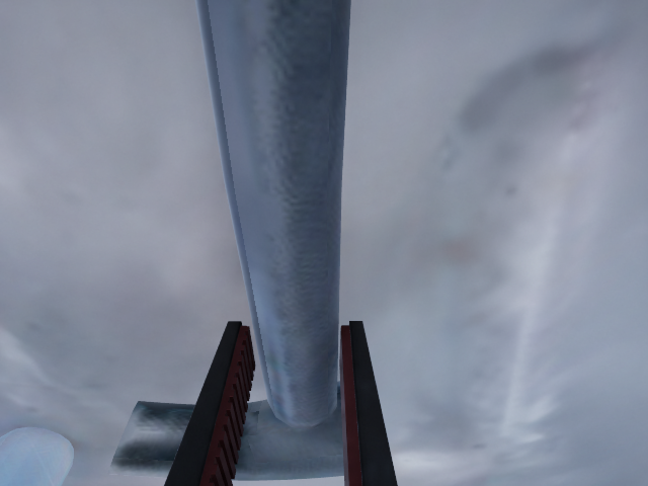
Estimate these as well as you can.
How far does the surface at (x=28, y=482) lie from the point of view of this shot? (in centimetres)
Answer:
24.3 centimetres
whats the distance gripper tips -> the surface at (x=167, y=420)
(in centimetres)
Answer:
8.2 centimetres
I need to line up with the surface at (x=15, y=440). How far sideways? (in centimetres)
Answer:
Left 20.8 centimetres
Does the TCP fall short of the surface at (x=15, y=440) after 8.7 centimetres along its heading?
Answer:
No
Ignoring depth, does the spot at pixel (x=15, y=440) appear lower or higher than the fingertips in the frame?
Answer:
Lower
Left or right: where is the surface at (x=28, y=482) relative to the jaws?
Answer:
Left
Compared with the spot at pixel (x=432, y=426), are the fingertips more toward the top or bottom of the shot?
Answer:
Top
